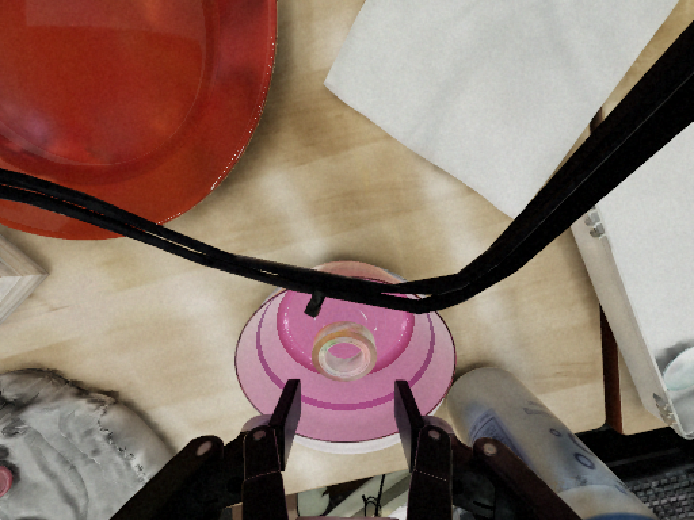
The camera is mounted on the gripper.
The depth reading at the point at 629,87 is 16.5 centimeters.
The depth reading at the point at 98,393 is 21.2 centimeters.
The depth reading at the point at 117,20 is 15.1 centimeters.
